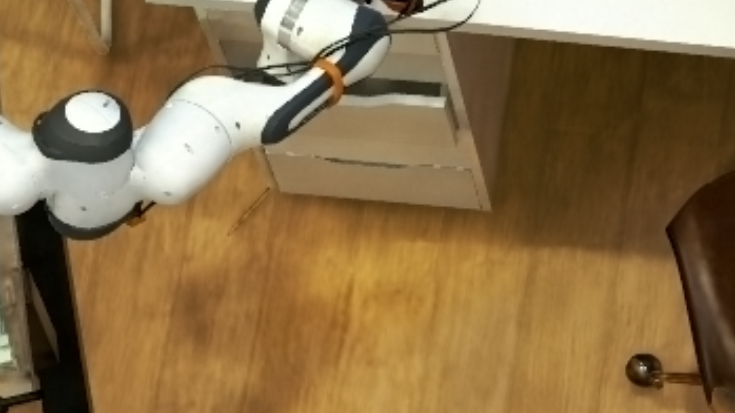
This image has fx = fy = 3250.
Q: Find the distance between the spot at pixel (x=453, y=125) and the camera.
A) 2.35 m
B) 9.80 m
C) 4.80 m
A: C)
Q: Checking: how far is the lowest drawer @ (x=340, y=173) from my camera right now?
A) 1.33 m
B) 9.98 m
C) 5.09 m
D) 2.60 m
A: C)
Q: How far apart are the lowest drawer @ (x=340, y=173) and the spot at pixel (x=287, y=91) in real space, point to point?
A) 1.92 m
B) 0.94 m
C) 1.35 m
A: B)
